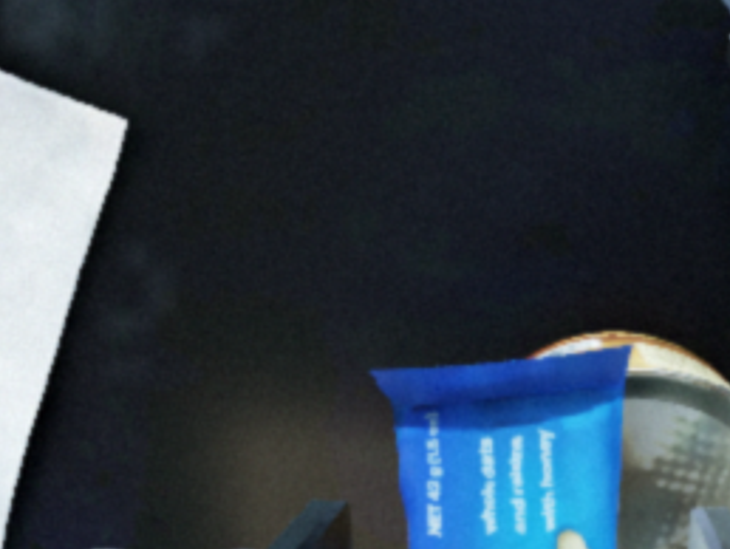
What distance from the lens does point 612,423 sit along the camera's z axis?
6.89 inches

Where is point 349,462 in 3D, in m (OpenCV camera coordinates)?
(-0.005, 0.053, 0.255)

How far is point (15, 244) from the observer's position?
26.6 cm

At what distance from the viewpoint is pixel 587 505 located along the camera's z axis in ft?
0.566

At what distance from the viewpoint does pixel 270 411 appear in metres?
0.259

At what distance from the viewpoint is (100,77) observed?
0.264 meters

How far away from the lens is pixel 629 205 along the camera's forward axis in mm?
235

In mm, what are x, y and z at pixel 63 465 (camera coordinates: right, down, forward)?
(-96, 60, 275)

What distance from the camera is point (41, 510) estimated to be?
0.278 metres

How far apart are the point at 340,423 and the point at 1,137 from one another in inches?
5.13

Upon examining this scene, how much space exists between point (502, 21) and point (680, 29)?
0.160 ft

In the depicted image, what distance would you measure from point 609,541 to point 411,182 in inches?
4.47

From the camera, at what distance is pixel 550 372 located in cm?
17.3
